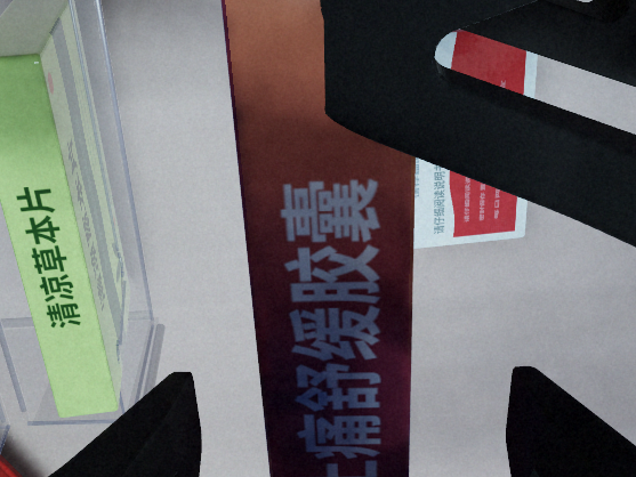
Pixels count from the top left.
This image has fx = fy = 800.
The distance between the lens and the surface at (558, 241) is 35.4 cm.
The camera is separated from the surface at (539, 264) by 36.0 cm.
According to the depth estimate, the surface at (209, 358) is 37.0 cm from the camera.
